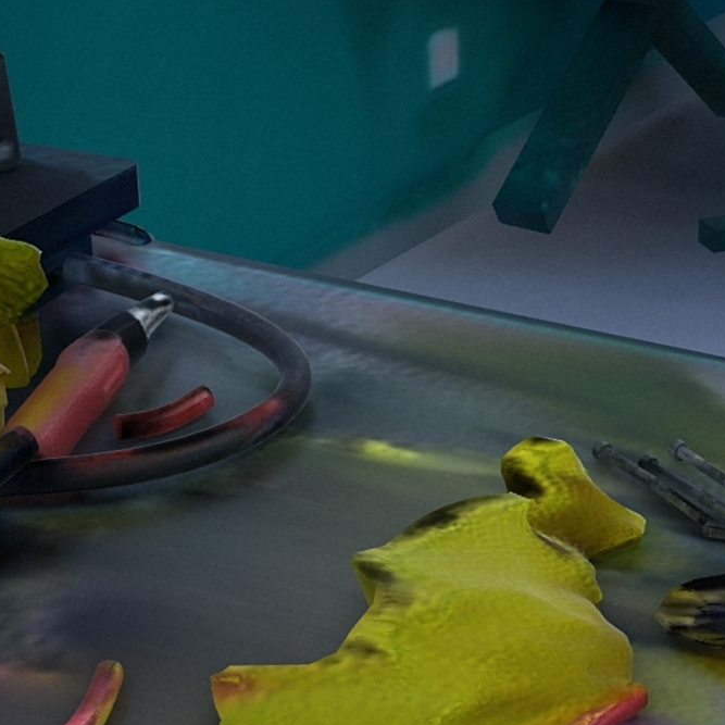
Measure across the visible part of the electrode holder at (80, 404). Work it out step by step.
True size ≈ 3.9 cm
Opposite edges: (65, 350), (119, 393)
Size in pixels = sqrt((119 - 65)^2 + (393 - 350)^2) = 69 px
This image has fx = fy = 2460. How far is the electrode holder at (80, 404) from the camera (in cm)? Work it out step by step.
Distance from the camera = focal length * true size / size in pixels = 2460 * 3.9 / 69 = 139.0 cm
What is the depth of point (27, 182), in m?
1.52
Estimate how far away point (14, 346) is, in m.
1.38
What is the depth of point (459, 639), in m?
1.10
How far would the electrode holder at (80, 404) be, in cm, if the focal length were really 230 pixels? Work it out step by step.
Distance from the camera = focal length * true size / size in pixels = 230 * 3.9 / 69 = 13.0 cm
